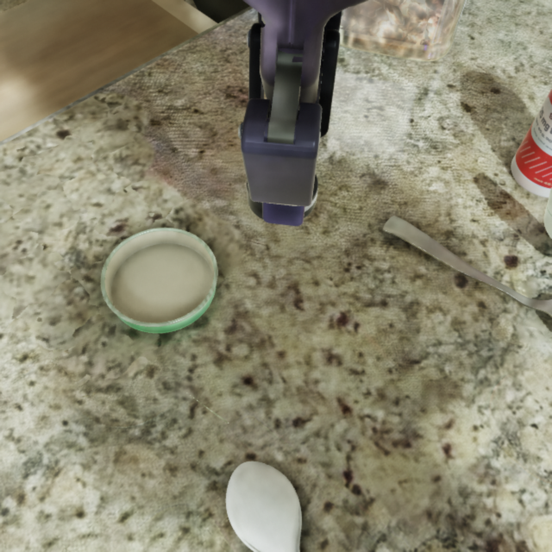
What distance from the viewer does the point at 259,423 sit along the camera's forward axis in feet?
1.03

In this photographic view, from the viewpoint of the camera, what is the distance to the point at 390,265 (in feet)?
1.22

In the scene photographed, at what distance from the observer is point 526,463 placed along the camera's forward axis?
0.30 m

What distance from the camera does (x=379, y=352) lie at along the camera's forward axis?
0.34 m

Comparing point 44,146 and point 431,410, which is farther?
point 44,146

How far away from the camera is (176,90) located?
46.1cm

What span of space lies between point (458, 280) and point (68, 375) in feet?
0.85

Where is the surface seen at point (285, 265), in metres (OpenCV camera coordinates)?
(0.007, -0.007, 0.371)

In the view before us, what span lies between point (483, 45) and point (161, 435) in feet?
1.45

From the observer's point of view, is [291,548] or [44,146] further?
[44,146]

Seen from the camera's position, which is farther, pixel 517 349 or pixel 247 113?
pixel 517 349

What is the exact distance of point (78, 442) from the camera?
306mm

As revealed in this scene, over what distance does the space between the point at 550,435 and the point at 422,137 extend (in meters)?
0.24

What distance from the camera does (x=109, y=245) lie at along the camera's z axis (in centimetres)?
37.7

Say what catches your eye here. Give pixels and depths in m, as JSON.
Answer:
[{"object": "white spoon", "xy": [267, 509], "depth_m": 0.276}, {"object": "metal spoon", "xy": [429, 244], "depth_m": 0.375}]

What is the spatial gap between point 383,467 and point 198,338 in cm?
13.3

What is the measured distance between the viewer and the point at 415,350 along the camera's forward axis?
34.0 centimetres

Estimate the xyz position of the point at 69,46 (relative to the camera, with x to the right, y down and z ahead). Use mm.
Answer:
(-241, -268, 632)
